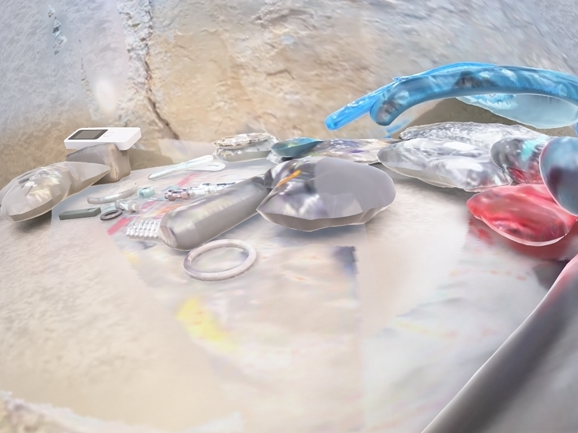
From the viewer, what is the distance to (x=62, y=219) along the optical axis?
24.5cm

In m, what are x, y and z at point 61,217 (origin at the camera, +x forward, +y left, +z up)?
(0.245, 0.236, -0.001)

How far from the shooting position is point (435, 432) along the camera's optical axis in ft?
0.088

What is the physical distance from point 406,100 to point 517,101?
0.636ft

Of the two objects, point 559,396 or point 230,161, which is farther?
point 230,161

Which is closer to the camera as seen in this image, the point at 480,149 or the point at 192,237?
the point at 192,237

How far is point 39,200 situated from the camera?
21.8 cm

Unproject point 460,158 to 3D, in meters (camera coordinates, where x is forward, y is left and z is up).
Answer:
(0.208, -0.138, 0.047)

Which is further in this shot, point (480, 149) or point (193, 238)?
point (480, 149)

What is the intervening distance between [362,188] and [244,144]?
0.233 m

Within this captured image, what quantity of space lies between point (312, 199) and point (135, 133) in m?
0.357

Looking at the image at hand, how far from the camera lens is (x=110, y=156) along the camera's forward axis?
36.8 centimetres

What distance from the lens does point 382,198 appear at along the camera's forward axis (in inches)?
6.39

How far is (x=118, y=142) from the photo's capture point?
0.369m

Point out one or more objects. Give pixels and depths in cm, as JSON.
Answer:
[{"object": "grey cylinder", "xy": [218, 219], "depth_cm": 16.7}]

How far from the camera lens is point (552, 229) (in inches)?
4.30

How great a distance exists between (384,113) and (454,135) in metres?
0.097

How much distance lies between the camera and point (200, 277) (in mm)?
135
